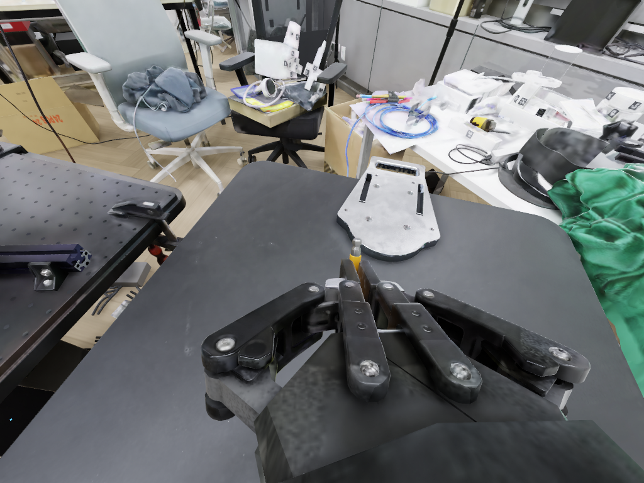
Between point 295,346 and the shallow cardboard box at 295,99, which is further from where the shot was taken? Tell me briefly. Looks like the shallow cardboard box at 295,99.
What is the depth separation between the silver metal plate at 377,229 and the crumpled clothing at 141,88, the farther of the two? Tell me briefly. It's 79.7 centimeters deeper.
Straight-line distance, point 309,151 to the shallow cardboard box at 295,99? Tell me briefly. About 69.7 centimeters, straight-line.
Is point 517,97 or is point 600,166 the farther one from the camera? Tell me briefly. Point 517,97 lies farther out.
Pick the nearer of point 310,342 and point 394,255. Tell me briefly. Point 310,342 is nearer the lens.
